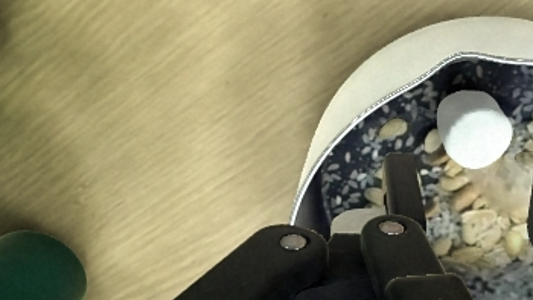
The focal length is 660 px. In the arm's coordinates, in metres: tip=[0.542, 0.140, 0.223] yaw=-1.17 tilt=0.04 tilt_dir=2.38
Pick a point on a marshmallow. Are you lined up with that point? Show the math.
Marshmallow: at (480, 139)
Where the gripper would land: (435, 57)
Gap right in the picture ≈ 0.018 m
Gap up in the picture ≈ -0.025 m
Picture right, in the arm's axes = (cos(yaw), sin(yaw)) = (cos(-1.17), sin(-1.17)) = (0.390, -0.921)
Picture up, in the arm's axes = (-sin(yaw), cos(yaw)) = (0.921, 0.390)
Move = gap right · picture right + gap up · picture up = 0.018 · (0.390, -0.921) + (-0.025) · (0.921, 0.390) = (-0.016, -0.026) m
New position = tip + move = (0.542, 0.140) + (-0.016, -0.026) = (0.526, 0.114) m
Length of the move = √((-0.016)² + (-0.026)²) = 0.031 m
Lined up (within 0.02 m)? 0.031 ≥ 0.02, so no
